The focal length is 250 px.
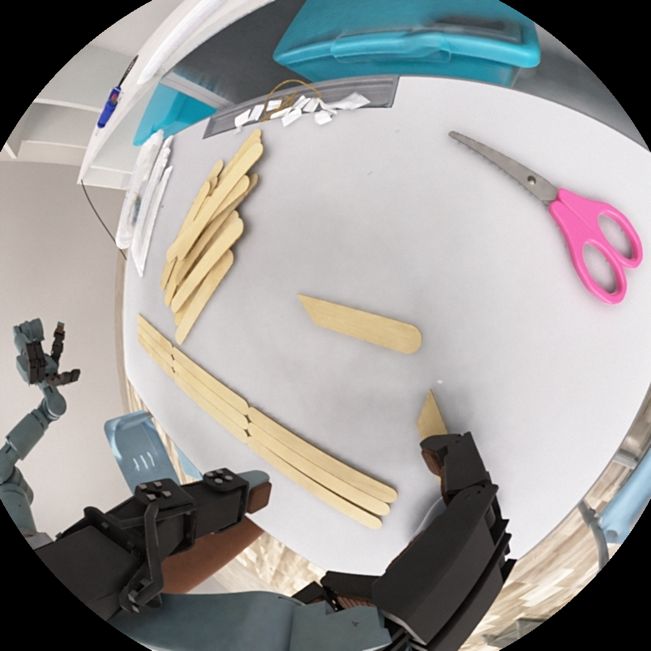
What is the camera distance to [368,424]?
164 mm

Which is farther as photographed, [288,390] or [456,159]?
[288,390]

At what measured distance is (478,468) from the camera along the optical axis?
0.236 ft

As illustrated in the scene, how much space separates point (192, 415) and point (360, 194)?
31.5cm

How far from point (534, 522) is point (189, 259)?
392 mm

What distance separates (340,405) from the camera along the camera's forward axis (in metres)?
0.174

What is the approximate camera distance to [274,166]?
0.594 feet

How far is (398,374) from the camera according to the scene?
0.151m

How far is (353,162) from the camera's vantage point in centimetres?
14.8

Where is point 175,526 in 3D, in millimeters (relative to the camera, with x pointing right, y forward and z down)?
(-62, 68, 83)

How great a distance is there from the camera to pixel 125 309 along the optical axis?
40.4 cm

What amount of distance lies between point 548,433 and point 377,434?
0.117 meters

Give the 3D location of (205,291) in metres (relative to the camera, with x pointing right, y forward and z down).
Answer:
(-0.121, 0.233, -0.034)

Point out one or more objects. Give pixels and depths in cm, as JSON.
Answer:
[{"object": "white wrapped stick packet", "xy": [125, 234], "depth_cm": 31.4}, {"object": "pink scissors", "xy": [569, 214], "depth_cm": 8.1}]

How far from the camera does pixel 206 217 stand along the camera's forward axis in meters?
0.210

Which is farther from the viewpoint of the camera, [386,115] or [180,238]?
[180,238]

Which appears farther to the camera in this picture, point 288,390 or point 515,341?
point 288,390

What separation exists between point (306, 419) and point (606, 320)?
22.1 centimetres
